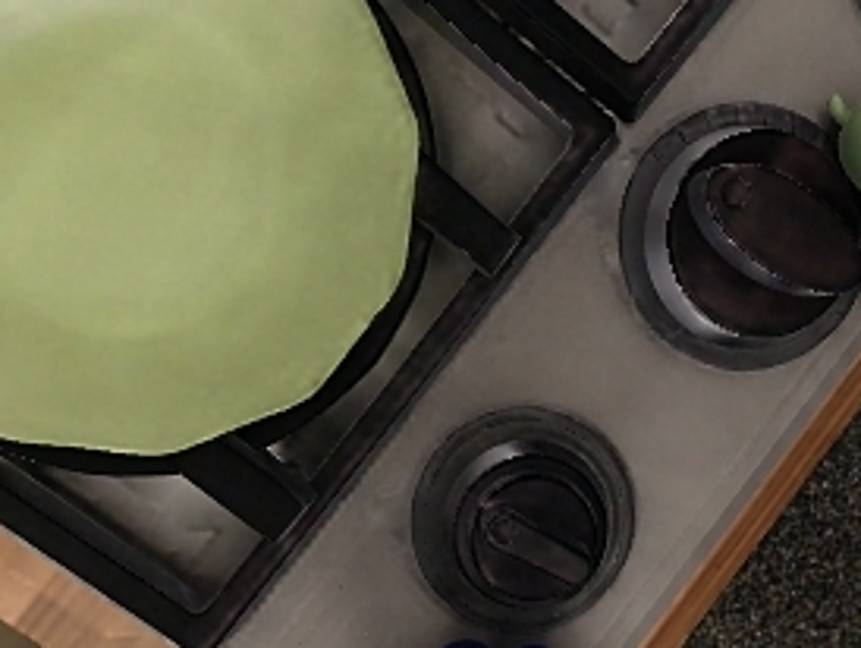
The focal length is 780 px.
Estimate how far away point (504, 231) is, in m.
0.15
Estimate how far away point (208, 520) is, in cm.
16.3
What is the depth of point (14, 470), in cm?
15.5
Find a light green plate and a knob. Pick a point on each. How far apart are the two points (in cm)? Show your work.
Light green plate: pixel (105, 199), depth ~ 13.6 cm
Knob: pixel (520, 533), depth ~ 15.0 cm
Offset in the image plane ~ 9.4 cm
Depth offset = 15.0 - 13.6 = 1.4 cm
Straight-line distance = sqrt(offset in the image plane**2 + depth offset**2) = sqrt(9.4**2 + 1.4**2) = 9.5 cm
